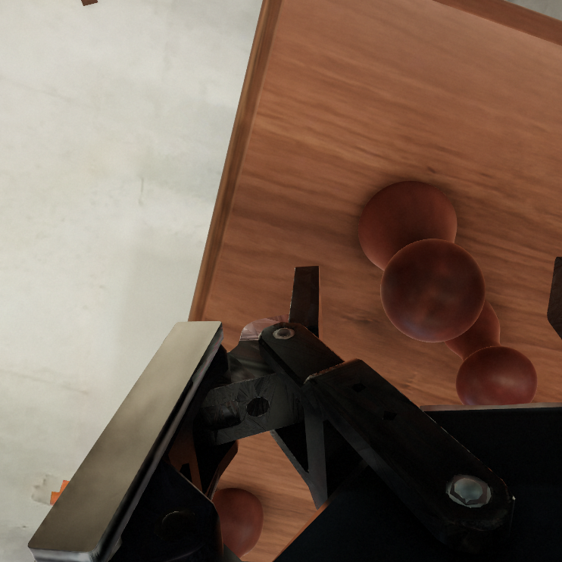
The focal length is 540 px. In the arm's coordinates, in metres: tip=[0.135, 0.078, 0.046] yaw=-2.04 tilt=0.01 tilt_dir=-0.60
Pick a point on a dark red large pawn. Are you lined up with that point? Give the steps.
Dark red large pawn: at (411, 235)
Where the gripper would land: (407, 226)
Gap right in the image: about -0.005 m
Gap up in the image: about 0.009 m
Image right, in the arm's axes = (cos(yaw), sin(yaw)) = (cos(-2.04), sin(-2.04)) = (-0.452, -0.892)
Image up, in the arm's axes = (-sin(yaw), cos(yaw)) = (0.892, -0.452)
Move = gap right * image right + gap up * image up = -0.005 * (-0.452, -0.892) + 0.009 * (0.892, -0.452) = (0.010, 0.000) m
Goal = tip + move = (0.135, 0.078) + (0.010, 0.000) = (0.145, 0.078) m
Distance to move = sqrt(0.010^2 + 0.000^2) = 0.010 m
Lined up (within 0.02 m)? 0.010 < 0.02, so yes
